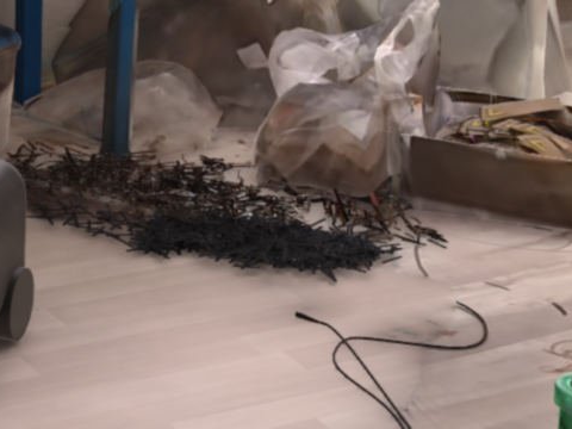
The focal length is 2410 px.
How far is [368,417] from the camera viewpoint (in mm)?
3111

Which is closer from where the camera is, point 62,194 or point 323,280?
point 323,280

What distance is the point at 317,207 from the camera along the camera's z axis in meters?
3.81

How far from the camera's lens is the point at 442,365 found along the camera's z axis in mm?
3277

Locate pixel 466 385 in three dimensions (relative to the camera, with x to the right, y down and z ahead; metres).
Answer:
(0.241, 0.228, 3.220)

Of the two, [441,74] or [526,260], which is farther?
[441,74]

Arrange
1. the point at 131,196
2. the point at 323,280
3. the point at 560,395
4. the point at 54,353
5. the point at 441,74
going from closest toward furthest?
the point at 560,395
the point at 54,353
the point at 323,280
the point at 131,196
the point at 441,74

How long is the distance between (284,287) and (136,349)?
1.037 feet

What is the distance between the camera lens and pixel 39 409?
3.08m

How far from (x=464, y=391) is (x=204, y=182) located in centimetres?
82.7

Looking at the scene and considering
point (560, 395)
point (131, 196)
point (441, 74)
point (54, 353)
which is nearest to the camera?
point (560, 395)

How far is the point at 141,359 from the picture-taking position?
10.632 feet

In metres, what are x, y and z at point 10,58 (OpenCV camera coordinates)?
(-0.449, -0.253, 3.924)

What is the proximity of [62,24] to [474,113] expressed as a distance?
2.529ft

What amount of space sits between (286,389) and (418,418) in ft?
0.61

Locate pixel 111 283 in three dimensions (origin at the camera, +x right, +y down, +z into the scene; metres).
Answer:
(-0.252, 0.099, 3.482)

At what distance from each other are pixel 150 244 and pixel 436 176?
0.49 meters

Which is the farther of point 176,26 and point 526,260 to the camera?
point 176,26

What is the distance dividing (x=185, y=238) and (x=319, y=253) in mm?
203

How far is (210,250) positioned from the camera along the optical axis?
140.46 inches

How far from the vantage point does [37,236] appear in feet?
11.93

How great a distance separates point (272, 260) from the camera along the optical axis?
3571 millimetres

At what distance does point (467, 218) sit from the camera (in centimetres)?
380.6
